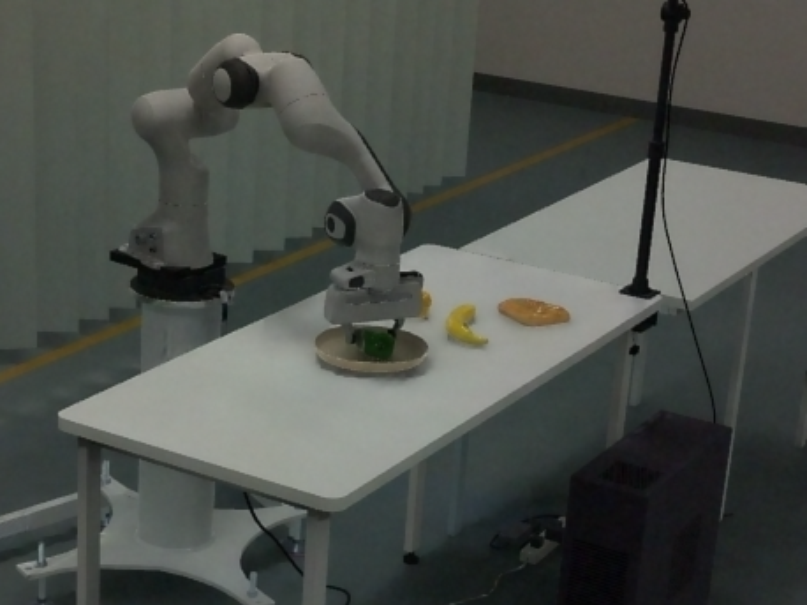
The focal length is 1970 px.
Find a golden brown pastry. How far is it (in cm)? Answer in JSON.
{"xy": [513, 309], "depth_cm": 413.6}
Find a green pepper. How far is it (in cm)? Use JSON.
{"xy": [377, 344], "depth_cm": 382.9}
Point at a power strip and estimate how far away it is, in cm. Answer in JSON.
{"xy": [552, 531], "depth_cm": 494.2}
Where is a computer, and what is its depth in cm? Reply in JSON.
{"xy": [666, 510], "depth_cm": 426.4}
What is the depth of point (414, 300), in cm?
385.5
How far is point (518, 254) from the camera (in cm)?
474.3
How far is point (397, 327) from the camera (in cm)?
387.6
